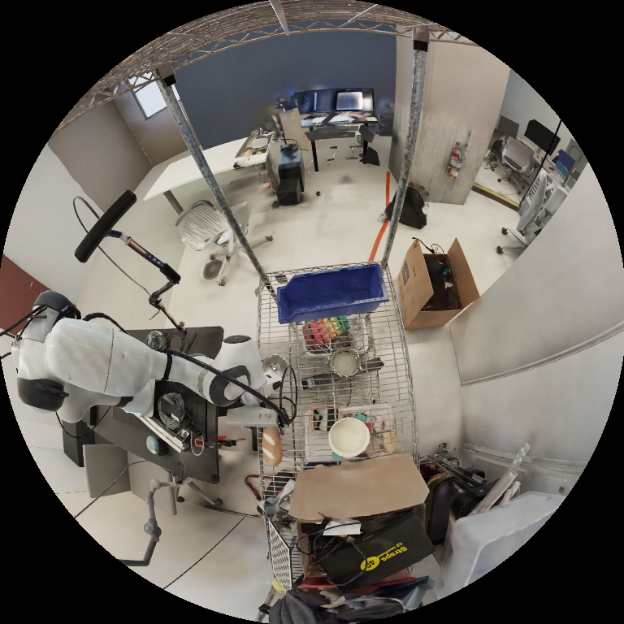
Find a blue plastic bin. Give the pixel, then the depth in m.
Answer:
[296,293], 0.785 m

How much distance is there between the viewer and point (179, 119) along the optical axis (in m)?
0.261

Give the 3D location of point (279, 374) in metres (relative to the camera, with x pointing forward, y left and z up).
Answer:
(0.715, 0.112, -0.212)

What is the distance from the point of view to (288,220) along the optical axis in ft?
6.555

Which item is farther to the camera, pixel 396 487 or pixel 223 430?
pixel 223 430

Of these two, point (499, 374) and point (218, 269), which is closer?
point (499, 374)

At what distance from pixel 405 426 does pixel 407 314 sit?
29.85 inches

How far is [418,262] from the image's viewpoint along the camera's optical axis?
1204 mm

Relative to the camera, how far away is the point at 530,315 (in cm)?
59.7

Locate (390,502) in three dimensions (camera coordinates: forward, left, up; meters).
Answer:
(0.368, -0.195, -0.475)

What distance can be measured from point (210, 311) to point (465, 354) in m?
1.971

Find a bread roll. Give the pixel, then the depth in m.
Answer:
(270, 436), 0.591 m

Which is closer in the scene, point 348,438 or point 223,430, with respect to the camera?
point 348,438

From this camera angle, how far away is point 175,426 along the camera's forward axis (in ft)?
1.994

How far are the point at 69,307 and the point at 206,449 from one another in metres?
0.632

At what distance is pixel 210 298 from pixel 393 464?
1.768 meters

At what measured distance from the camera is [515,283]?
0.684m

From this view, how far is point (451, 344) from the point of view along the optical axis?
4.425ft

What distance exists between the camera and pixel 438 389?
1243mm
